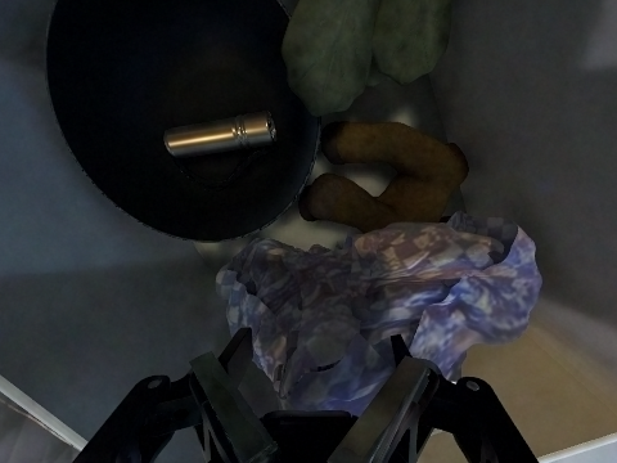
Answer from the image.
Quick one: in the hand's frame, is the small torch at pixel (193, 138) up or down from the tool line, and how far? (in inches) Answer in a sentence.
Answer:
The gripper's vertical error to the small torch at pixel (193, 138), expressed in its own frame, is 5.3 inches up.
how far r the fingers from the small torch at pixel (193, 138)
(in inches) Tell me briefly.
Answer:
Roughly 7.0 inches.
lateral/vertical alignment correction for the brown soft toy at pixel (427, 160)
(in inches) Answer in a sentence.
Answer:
Shift it 3.1 inches to the right and 4.6 inches up.
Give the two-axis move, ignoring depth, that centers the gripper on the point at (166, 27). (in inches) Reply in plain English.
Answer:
4.5 inches to the left and 8.4 inches up in the gripper's own frame.
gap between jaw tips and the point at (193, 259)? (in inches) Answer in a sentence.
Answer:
The gap is 6.3 inches.
